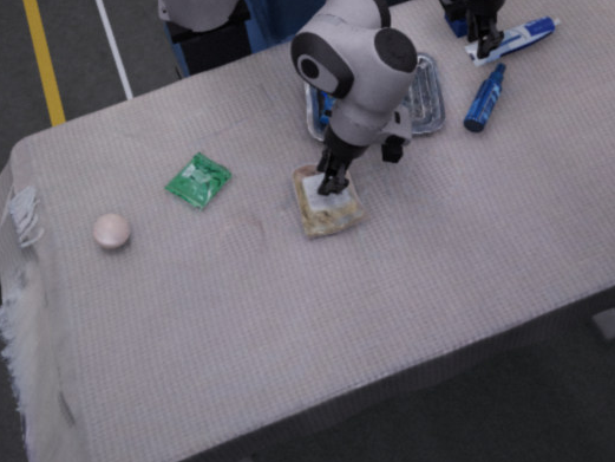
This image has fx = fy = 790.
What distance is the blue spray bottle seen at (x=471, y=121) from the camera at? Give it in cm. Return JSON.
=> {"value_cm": 143}
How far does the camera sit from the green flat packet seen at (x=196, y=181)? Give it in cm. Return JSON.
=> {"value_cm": 145}
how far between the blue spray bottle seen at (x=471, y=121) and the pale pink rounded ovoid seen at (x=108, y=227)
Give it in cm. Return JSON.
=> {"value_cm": 68}
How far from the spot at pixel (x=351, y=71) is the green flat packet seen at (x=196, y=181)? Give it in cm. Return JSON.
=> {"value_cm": 46}
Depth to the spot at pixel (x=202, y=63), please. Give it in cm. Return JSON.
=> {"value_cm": 169}
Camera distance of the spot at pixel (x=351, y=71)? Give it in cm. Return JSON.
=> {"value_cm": 110}
